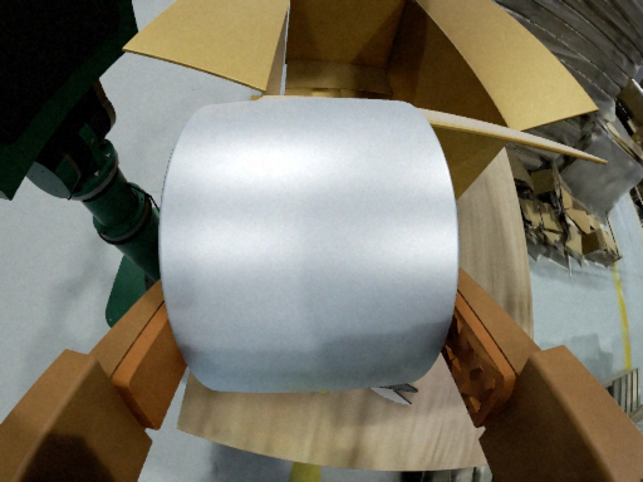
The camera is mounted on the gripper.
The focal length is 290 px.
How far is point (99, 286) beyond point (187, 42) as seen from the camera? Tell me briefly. It's 861 millimeters farther away.
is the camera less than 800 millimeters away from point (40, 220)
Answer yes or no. No.
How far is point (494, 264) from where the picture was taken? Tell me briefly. Roughly 516 millimeters from the viewpoint.
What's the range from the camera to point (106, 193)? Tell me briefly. It's roughly 412 millimeters from the lens.
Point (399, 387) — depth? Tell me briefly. It's roughly 385 millimeters from the lens.
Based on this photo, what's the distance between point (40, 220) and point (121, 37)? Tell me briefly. They're about 1610 millimeters apart.
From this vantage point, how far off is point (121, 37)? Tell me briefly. Estimated at 277 millimeters.
